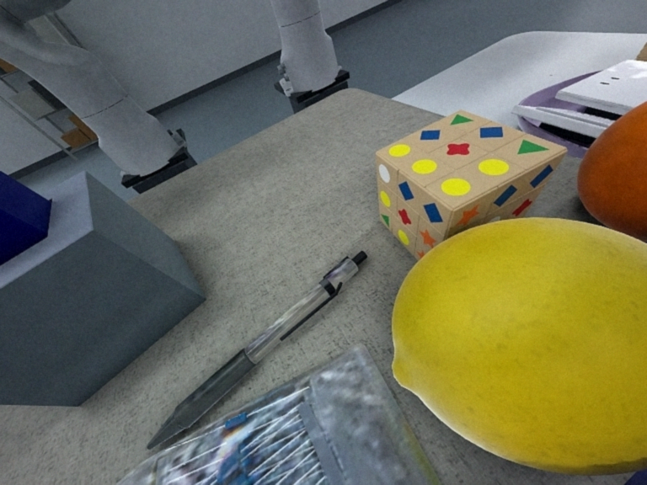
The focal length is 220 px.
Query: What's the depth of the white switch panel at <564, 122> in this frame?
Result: ~7.3 in
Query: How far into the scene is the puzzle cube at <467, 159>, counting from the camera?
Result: ~3.8 in
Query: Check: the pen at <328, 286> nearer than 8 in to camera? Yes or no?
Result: yes
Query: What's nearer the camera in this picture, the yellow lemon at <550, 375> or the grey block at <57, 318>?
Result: the yellow lemon
